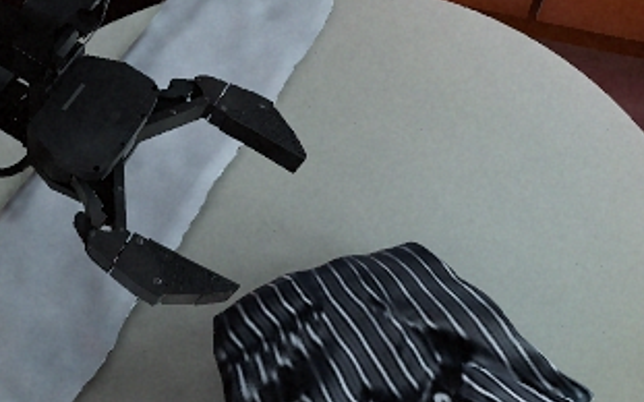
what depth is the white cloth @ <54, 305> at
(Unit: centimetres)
~66.4 centimetres
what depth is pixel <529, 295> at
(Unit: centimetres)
~68.2 centimetres
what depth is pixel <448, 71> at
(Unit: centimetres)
~82.1 centimetres
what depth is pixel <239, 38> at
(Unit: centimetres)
~83.0 centimetres
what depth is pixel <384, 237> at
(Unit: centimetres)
~71.1 centimetres
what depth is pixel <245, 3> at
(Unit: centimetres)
~86.1 centimetres
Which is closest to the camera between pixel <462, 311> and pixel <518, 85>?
pixel <462, 311>
